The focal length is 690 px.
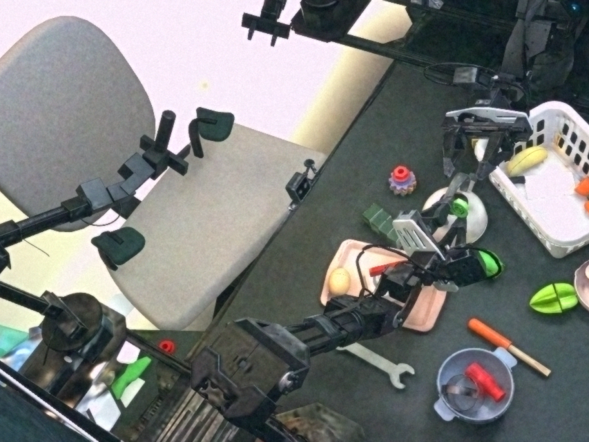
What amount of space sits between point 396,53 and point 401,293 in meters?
0.76

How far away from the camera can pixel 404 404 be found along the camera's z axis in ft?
3.82

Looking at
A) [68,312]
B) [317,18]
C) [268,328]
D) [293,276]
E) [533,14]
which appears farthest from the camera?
[317,18]

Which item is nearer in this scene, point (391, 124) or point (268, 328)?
point (268, 328)

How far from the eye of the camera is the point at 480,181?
1.37 metres

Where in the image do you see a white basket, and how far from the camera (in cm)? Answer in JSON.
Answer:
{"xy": [556, 218], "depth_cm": 128.5}

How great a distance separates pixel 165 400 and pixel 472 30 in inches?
41.92

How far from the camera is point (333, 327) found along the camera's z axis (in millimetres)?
861

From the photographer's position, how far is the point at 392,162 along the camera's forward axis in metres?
1.44

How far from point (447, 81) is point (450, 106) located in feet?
0.25

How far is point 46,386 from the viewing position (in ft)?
4.08

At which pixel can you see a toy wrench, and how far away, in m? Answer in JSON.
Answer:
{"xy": [387, 364], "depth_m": 1.196}

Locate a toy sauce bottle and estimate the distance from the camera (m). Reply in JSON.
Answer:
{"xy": [489, 386], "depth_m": 1.115}

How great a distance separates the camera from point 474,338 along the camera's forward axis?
3.940 ft

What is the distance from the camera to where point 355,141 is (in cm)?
148.7

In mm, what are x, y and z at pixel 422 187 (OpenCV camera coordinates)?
(259, -68, 1390)

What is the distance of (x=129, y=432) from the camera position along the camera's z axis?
4.050ft

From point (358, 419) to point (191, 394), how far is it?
12.11 inches

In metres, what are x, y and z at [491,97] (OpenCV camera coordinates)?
(0.324, -0.204, 1.130)

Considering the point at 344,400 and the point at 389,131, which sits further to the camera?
the point at 389,131
